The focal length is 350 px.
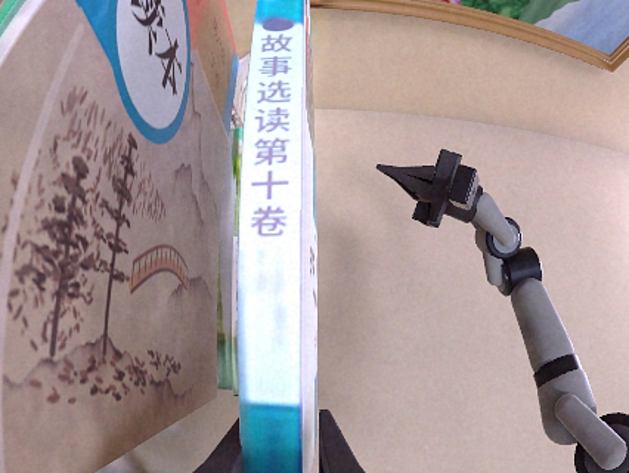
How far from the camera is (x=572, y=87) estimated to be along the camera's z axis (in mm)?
823

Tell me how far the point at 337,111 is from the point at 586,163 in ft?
3.483

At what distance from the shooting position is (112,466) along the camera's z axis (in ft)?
2.697

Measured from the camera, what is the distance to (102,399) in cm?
7.0

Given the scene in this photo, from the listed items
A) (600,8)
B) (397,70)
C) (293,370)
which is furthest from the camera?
(397,70)

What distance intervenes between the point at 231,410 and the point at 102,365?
3.148 feet

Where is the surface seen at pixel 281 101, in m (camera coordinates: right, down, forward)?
(-0.009, -0.038, 0.092)

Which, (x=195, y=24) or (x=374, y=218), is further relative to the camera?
(x=374, y=218)

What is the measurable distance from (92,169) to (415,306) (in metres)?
0.991

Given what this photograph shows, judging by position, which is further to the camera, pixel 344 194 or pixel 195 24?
pixel 344 194

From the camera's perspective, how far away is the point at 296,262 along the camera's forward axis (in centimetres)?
8.4

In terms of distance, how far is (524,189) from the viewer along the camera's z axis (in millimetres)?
1067

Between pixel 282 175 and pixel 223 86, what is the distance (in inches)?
6.40

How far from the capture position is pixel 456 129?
1107 mm

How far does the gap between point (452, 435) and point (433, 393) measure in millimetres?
162

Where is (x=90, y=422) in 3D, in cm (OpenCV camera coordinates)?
(-5.3, 4.4, 6.2)

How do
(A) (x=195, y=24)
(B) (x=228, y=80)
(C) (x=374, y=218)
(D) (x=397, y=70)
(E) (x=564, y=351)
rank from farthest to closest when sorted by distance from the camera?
1. (C) (x=374, y=218)
2. (D) (x=397, y=70)
3. (E) (x=564, y=351)
4. (B) (x=228, y=80)
5. (A) (x=195, y=24)

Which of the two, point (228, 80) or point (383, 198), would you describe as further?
point (383, 198)

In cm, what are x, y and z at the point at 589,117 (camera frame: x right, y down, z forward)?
(102.4, -44.5, 95.0)

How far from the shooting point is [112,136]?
0.264 ft

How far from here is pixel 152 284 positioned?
11.1 centimetres

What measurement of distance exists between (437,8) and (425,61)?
0.216m

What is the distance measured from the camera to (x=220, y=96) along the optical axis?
209mm
